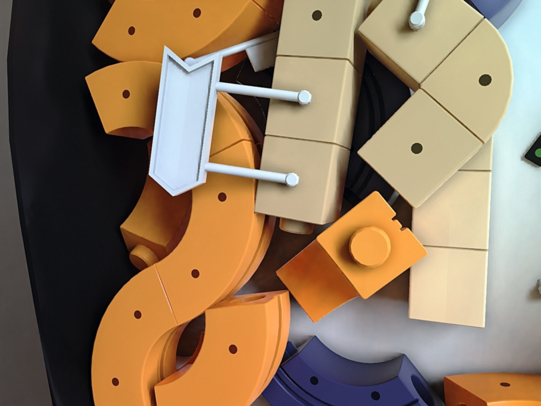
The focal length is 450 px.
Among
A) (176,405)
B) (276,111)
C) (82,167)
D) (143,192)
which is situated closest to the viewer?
(276,111)

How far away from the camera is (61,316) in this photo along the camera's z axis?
0.233 meters

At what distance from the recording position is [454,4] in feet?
0.569

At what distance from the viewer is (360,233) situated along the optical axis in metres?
0.183

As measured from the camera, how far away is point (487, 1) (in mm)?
199

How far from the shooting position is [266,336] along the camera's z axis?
0.207 metres

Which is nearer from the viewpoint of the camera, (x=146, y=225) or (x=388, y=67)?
(x=388, y=67)

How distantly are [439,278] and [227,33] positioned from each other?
15.2cm

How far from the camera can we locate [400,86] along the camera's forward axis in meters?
0.214

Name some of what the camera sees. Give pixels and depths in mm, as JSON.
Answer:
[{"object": "orange curved track", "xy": [242, 320], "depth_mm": 211}, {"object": "white toy post", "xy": [417, 20], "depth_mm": 174}]

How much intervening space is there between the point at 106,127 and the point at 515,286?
0.225 m

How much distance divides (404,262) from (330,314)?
3.56 inches

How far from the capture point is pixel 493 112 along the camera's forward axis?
0.169 m

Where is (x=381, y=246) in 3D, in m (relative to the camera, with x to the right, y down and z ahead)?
(0.044, 0.018, 0.181)

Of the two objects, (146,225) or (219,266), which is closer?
(219,266)

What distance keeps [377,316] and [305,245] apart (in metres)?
0.058

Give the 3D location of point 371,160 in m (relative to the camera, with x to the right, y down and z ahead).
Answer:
(0.042, -0.017, 0.186)

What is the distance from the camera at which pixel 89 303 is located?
25.1cm
